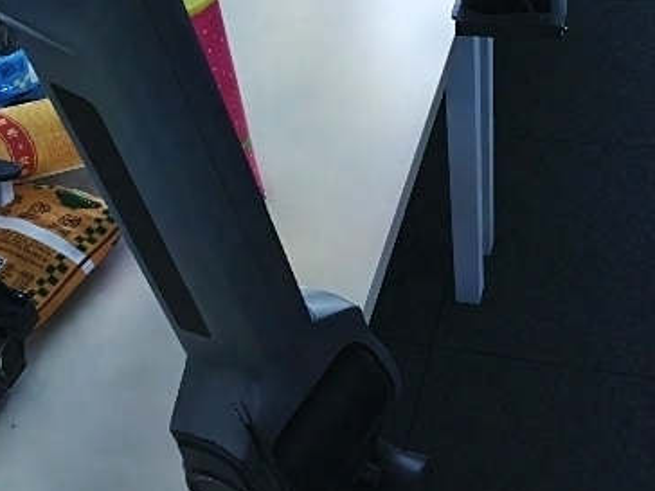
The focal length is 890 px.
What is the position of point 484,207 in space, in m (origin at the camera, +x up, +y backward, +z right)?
(0.069, -1.629, 0.288)

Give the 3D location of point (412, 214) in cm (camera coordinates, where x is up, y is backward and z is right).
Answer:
(6.3, -182.2, 17.5)

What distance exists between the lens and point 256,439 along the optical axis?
34.4 centimetres

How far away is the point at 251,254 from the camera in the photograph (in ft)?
1.082

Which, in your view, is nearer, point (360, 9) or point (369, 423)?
point (369, 423)

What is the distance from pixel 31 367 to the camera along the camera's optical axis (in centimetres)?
67.1

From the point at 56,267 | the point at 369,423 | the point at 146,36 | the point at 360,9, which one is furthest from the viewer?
the point at 360,9

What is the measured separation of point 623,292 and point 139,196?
143.6 centimetres

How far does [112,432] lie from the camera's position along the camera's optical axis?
0.620m

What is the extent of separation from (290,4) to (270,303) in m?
0.723

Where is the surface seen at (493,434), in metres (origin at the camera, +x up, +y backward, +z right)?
(-0.302, -1.440, 0.267)

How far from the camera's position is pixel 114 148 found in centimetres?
29.5

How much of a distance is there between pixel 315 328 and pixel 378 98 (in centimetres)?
51.8

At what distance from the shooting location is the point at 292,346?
0.361m

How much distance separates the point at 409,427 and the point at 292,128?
2.525 ft

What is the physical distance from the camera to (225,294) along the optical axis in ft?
1.075

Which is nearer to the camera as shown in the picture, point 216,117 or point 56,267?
point 216,117

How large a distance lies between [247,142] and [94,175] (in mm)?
405

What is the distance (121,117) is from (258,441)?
135 millimetres

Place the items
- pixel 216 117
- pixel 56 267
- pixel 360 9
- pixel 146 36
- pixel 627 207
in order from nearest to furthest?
pixel 146 36 < pixel 216 117 < pixel 56 267 < pixel 360 9 < pixel 627 207

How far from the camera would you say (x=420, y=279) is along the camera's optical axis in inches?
66.71

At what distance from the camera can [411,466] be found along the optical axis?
0.433m
